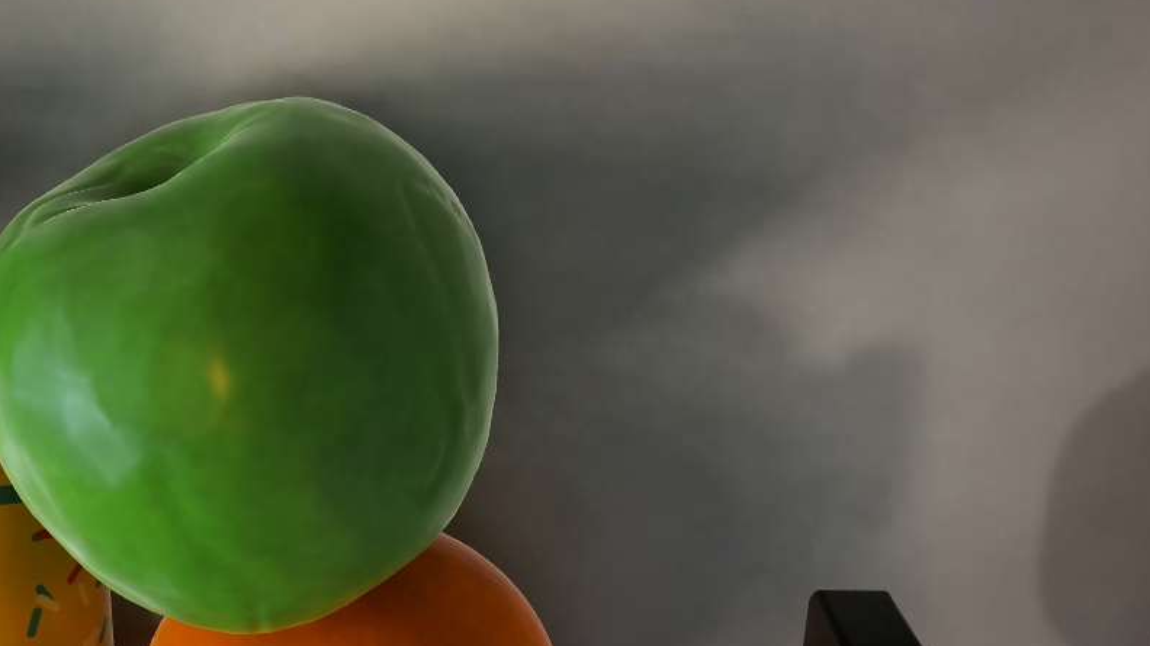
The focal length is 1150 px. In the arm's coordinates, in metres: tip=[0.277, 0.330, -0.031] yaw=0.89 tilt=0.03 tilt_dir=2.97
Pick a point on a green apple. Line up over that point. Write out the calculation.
Green apple: at (289, 420)
Going straight down, the gripper lands at: (380, 473)
Offset right in the picture ≈ -0.010 m
Offset up in the picture ≈ 0.010 m
Picture right, in the arm's axes = (cos(yaw), sin(yaw)) = (cos(0.89), sin(0.89)) = (0.629, 0.777)
Picture up, in the arm's axes = (-sin(yaw), cos(yaw)) = (-0.777, 0.629)
Move = offset right × picture right + offset up × picture up = -0.010 × (0.629, 0.777) + 0.010 × (-0.777, 0.629) = (-0.014, -0.001) m
New position = tip + move = (0.277, 0.330) + (-0.014, -0.001) = (0.263, 0.329) m
Distance to move = √((-0.014)² + (-0.001)²) = 0.014 m
Lined up to begin with (within 0.02 m)? 0.014 < 0.02, so yes
